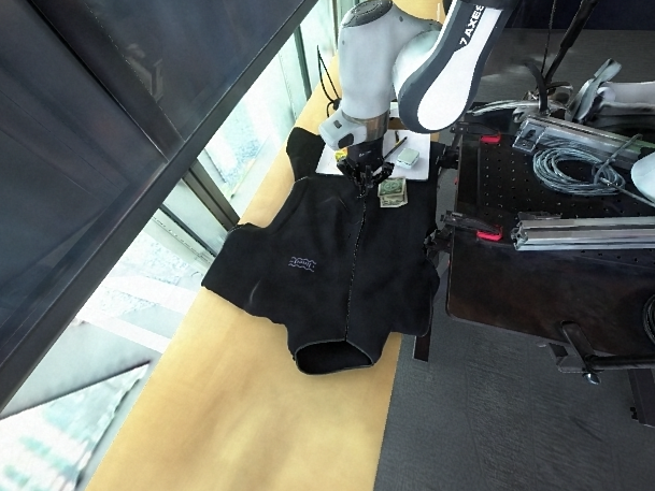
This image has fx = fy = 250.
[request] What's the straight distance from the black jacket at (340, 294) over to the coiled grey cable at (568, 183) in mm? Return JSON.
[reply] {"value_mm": 484}
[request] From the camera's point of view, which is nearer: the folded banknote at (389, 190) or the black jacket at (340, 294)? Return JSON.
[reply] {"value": "black jacket"}
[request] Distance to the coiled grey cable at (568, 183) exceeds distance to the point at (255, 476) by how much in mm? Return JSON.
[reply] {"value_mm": 62}
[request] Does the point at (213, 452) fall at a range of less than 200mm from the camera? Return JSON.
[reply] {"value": false}
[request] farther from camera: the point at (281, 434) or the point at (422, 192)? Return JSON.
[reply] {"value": "point at (422, 192)"}
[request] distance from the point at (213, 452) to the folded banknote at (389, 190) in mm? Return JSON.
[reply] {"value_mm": 644}
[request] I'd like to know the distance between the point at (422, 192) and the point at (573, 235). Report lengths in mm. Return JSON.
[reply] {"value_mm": 301}
